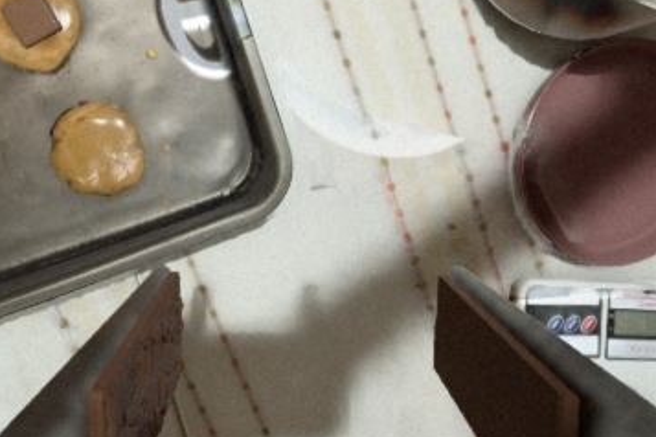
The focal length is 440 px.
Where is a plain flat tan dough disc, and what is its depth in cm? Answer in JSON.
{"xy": [113, 151], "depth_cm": 29.6}
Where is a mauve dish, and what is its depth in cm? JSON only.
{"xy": [585, 177], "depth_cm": 36.1}
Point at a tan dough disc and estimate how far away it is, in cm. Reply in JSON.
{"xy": [46, 28], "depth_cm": 27.6}
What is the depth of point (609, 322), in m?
0.365
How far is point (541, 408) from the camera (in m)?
0.064
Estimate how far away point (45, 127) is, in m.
0.295
